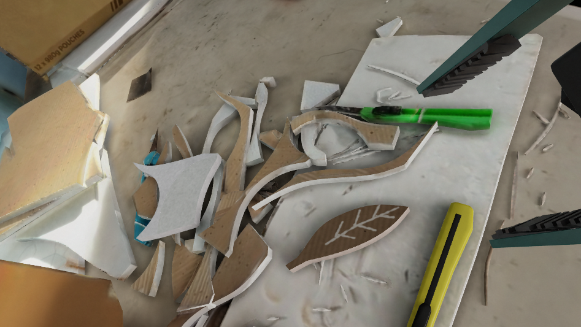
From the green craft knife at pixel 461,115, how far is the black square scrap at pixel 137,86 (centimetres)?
57.9

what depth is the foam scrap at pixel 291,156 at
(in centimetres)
33.9

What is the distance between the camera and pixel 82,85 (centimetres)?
64.4

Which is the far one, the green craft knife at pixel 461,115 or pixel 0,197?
pixel 0,197

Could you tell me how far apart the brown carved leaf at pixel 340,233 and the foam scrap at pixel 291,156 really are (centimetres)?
10.2

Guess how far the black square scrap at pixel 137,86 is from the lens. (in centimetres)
62.3

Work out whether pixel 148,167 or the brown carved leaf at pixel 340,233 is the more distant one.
pixel 148,167

